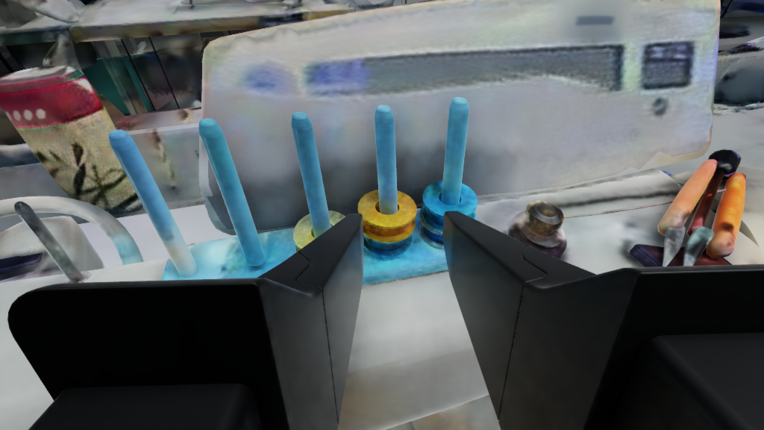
[request] Measure how far the blue bobbin stand @ <215, 255> sits above or below the gripper's centerline in the wrist view. Measure in cm.
[reply] Down: 2 centimetres
[request] What lateral offset do the fingertips have to make up to be aligned with the blue bobbin stand @ <215, 255> in cm?
[reply] Left: 7 centimetres
[request] Determine the axial distance between the fingertips and the blue bobbin stand @ <215, 255>. Measure in cm.
[reply] 2 centimetres
[request] gripper has to go right for the bobbin @ <436, 241>?
[reply] Yes
[request] Tell me how the hand must move, in its own frame, to be at the orange thread snips @ <727, 231>. Measure in cm.
[reply] Right: 13 centimetres, down: 1 centimetre and forward: 2 centimetres
[request] In gripper coordinates, how is the spot at pixel <595, 22> offset from the fingertips in cm?
[reply] Right: 9 centimetres, up: 6 centimetres and forward: 8 centimetres
[request] To get the tool pointing straight at the spot at pixel <29, 289>, which way do I go and by how much in cm?
[reply] Left: 14 centimetres and down: 3 centimetres
[request] How far are the fingers' ends from the spot at pixel <122, 272> in cm?
[reply] 12 centimetres
